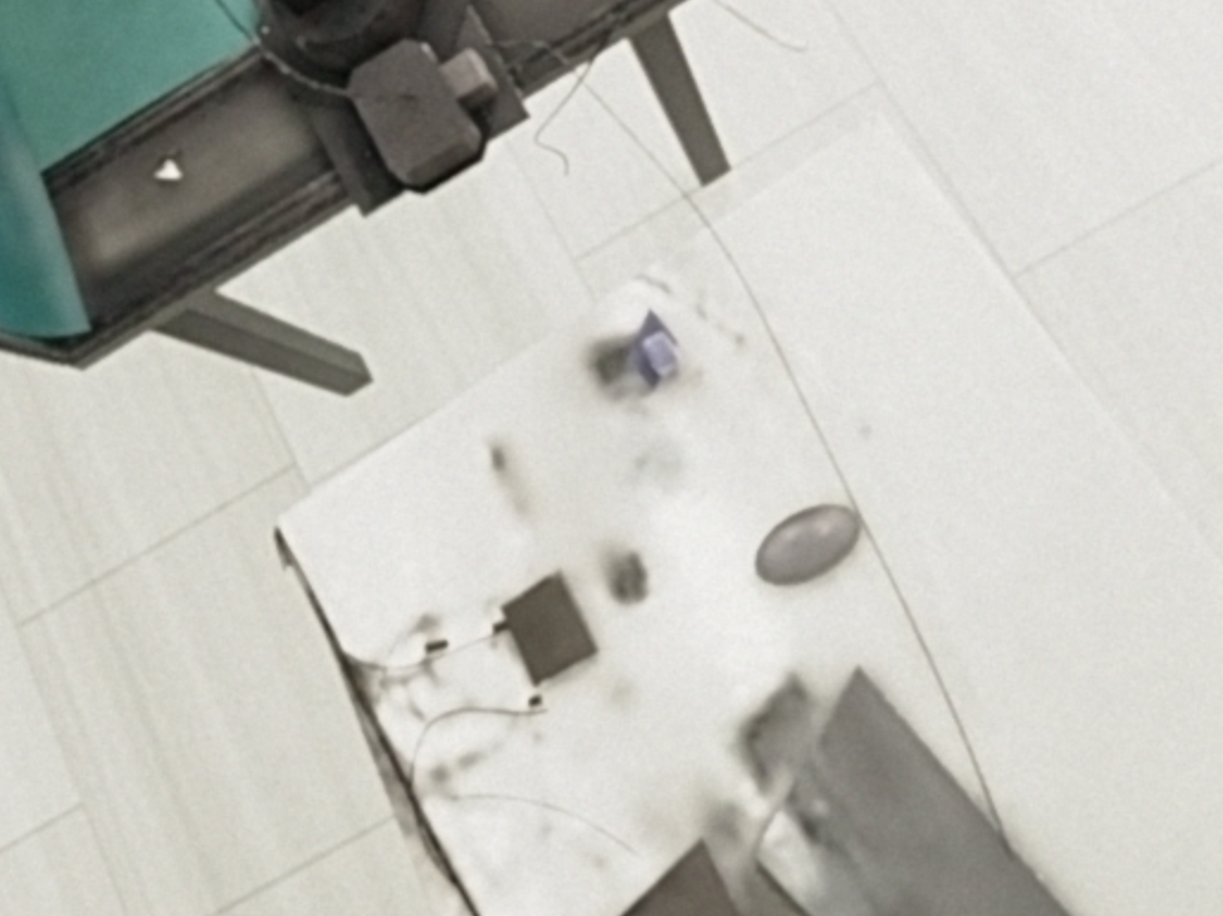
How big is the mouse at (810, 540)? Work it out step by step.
Actual span ≈ 9.5 cm
Edges: (767, 585), (846, 505)
Span in pixels = sqrt((846 - 767)^2 + (585 - 505)^2) = 112 px
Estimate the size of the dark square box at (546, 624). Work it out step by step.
Actual span ≈ 7.7 cm
Edges: (528, 588), (568, 668)
Span in pixels = sqrt((568 - 528)^2 + (668 - 588)^2) = 89 px
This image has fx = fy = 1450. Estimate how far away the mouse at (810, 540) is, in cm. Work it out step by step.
Distance = focal length * actual span / span in pixels = 1450 * 9.5 / 112 = 123.0 cm
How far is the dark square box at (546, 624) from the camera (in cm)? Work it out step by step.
Distance = focal length * actual span / span in pixels = 1450 * 7.7 / 89 = 125.4 cm
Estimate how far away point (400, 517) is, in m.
1.337
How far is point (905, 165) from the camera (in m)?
1.291
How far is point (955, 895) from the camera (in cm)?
114.4
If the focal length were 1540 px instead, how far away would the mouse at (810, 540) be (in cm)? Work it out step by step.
Distance = focal length * actual span / span in pixels = 1540 * 9.5 / 112 = 130.6 cm
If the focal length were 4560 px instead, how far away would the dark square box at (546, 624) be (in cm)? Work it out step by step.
Distance = focal length * actual span / span in pixels = 4560 * 7.7 / 89 = 394.5 cm
